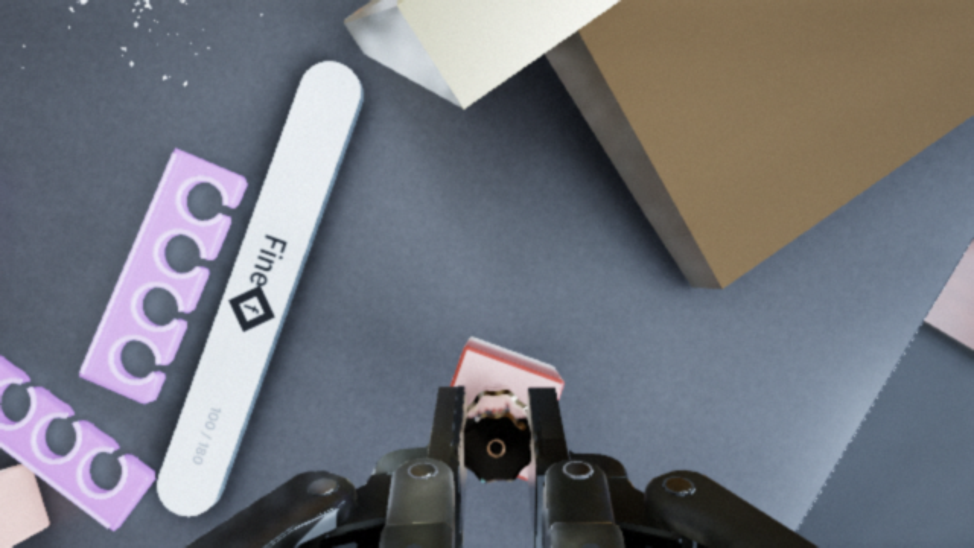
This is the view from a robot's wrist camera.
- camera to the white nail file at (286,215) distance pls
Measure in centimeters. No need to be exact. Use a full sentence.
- Seen from the camera, the white nail file at (286,215) lies at a depth of 29 centimetres.
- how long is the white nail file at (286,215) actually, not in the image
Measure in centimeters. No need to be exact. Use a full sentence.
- From one end to the other, the white nail file at (286,215) is roughly 17 centimetres.
